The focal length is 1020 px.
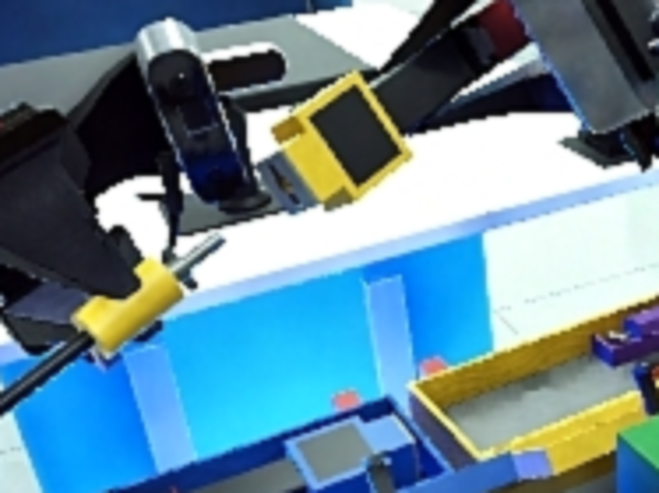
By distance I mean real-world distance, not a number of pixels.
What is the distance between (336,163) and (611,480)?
0.20 meters

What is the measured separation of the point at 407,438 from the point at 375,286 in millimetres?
421

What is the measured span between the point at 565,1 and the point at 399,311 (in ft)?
1.86

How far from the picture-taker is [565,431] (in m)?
0.45

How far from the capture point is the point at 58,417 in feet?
2.76

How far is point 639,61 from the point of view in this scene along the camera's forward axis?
0.34 meters

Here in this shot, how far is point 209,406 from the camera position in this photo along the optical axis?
2.878 feet

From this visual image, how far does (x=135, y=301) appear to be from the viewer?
37.5 cm

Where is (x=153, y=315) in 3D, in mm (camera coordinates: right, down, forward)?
(-61, 25, 379)

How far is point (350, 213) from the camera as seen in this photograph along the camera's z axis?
77.5 centimetres

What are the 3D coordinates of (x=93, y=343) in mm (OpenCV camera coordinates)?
(-80, 34, 374)

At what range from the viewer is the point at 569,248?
7.721ft

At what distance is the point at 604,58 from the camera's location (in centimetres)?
33.8

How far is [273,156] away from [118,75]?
0.298ft

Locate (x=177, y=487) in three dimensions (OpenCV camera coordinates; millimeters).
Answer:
(-67, 109, 474)

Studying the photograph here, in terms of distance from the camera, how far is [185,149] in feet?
1.50

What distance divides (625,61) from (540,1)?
35 mm
